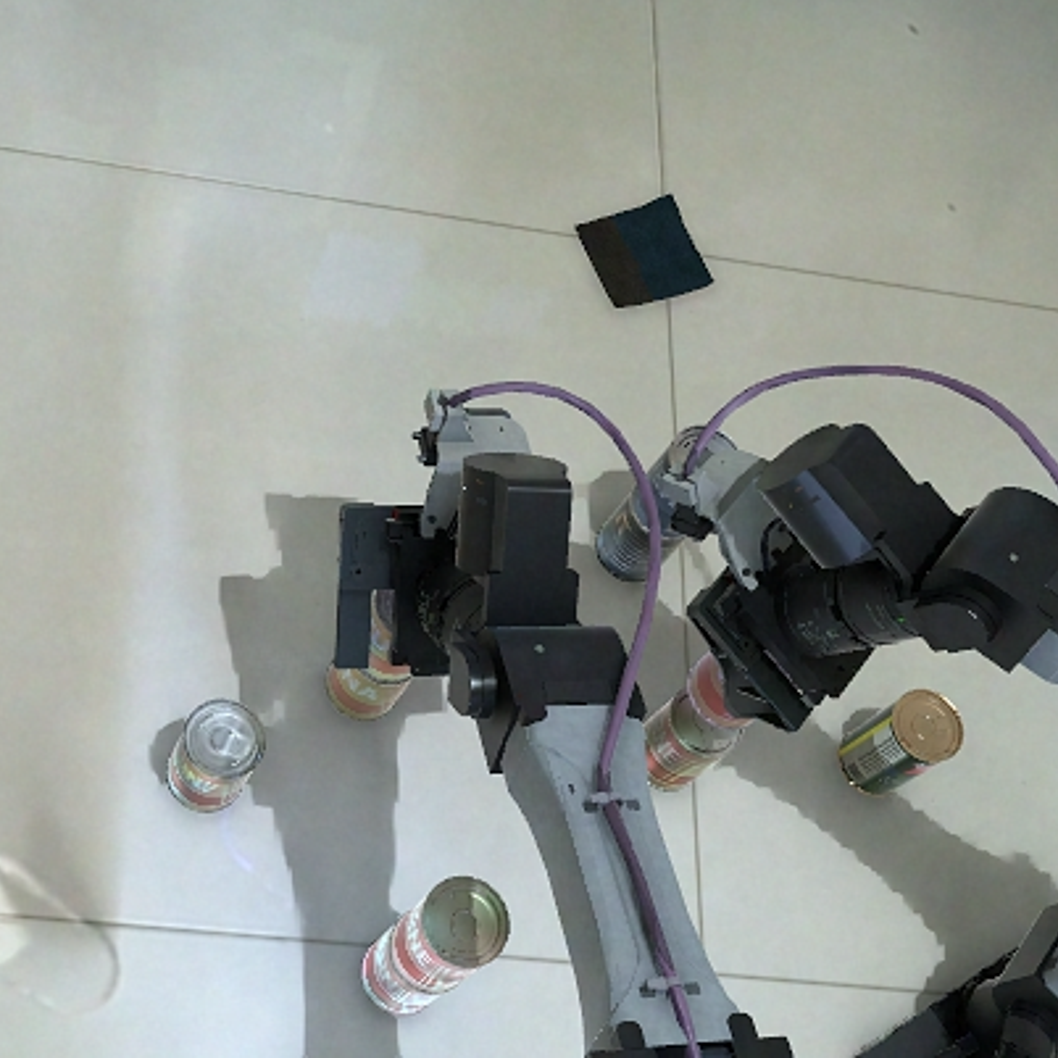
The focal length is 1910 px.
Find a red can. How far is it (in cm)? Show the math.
Position in the image: (377, 967)
Edge pixels: (368, 947), (418, 1012)
Size in pixels = √((418 − 368)² + (1012 − 947)²) = 82 px
Actual size ≈ 5.1 cm
Depth = focal length × actual size ÷ size in pixels = 1910 × 5.1 ÷ 82 = 118.8 cm
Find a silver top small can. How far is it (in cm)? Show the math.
Position in the image: (214, 767)
Edge pixels: (179, 737), (251, 773)
Size in pixels = √((251 − 179)² + (773 − 737)²) = 80 px
Actual size ≈ 5.1 cm
Depth = focal length × actual size ÷ size in pixels = 1910 × 5.1 ÷ 80 = 121.8 cm
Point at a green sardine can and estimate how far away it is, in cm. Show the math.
Position in the image: (888, 743)
Edge pixels: (880, 710), (920, 776)
Size in pixels = √((920 − 880)² + (776 − 710)²) = 77 px
Actual size ≈ 5.2 cm
Depth = focal length × actual size ÷ size in pixels = 1910 × 5.2 ÷ 77 = 129.0 cm
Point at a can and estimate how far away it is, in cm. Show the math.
Position in the image: (435, 925)
Edge pixels: (420, 903), (477, 968)
Size in pixels = √((477 − 420)² + (968 − 903)²) = 86 px
Actual size ≈ 4.9 cm
Depth = focal length × actual size ÷ size in pixels = 1910 × 4.9 ÷ 86 = 108.8 cm
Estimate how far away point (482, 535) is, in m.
1.01
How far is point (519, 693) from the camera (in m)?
0.93
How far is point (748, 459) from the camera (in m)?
1.14
